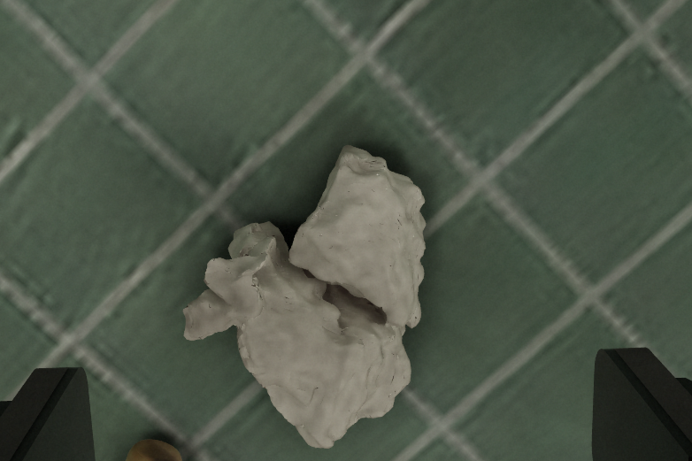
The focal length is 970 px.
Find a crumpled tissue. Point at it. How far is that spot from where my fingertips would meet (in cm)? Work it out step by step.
Where the fingertips would meet: pixel (341, 405), depth ≈ 15.4 cm
Crumpled tissue: pixel (336, 369), depth ≈ 19.6 cm
Forward = object depth − fingertip depth = 19.6 − 15.4 = 4.2 cm
Right of the fingertips ≈ 0.0 cm
Down from the fingertips ≈ 0.1 cm
Distance = √(forward² + right² + down²) = √(4.2² + 0.0² + 0.1²) = 4.2 cm
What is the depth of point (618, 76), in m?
0.213
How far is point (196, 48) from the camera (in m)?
0.212
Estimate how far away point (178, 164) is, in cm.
21.7
